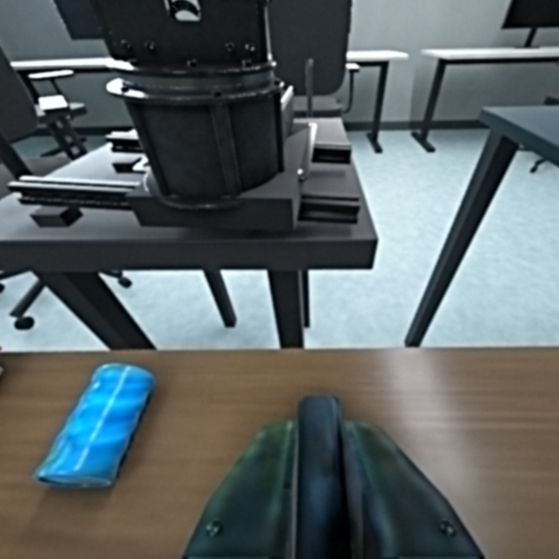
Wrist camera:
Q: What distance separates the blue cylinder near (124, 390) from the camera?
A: 10.8 cm
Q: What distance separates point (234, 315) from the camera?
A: 106.3 cm
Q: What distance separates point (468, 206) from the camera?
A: 50.6 cm
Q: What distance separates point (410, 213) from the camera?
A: 154.9 cm
